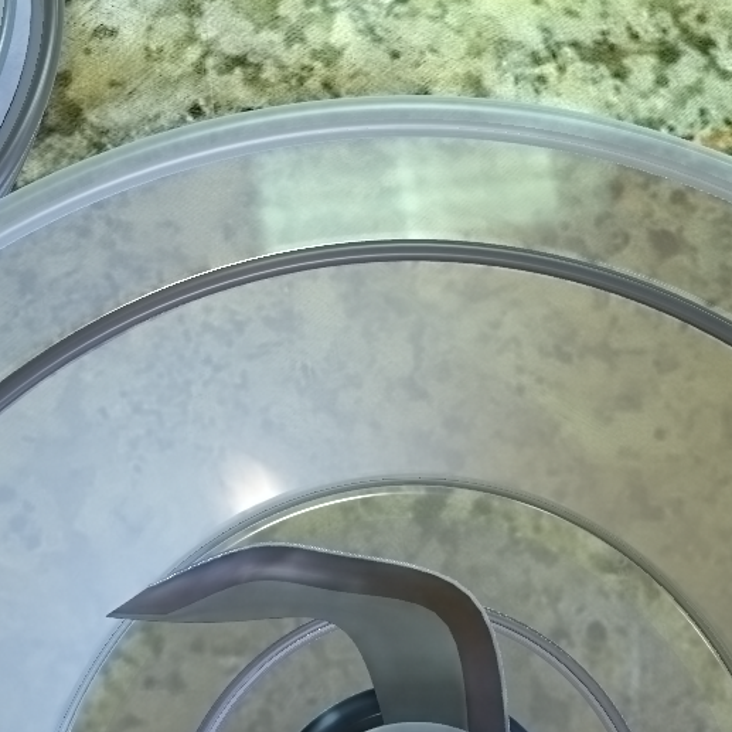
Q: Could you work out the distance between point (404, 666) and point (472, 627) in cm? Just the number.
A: 1.6
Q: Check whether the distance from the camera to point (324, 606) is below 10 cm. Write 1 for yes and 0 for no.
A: 0
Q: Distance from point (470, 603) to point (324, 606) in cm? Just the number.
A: 3.1
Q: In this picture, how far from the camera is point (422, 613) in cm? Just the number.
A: 23.7
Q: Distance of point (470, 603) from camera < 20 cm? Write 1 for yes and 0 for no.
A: 0
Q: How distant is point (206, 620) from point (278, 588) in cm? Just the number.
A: 1.6
